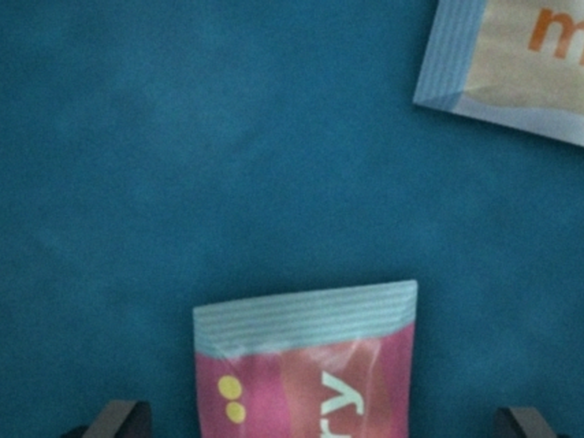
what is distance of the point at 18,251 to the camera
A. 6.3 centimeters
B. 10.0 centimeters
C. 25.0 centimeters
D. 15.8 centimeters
D
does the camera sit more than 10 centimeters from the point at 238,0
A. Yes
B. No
A
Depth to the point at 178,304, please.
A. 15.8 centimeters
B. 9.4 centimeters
A
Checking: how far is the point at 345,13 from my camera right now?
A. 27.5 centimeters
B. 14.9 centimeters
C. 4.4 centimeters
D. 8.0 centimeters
B
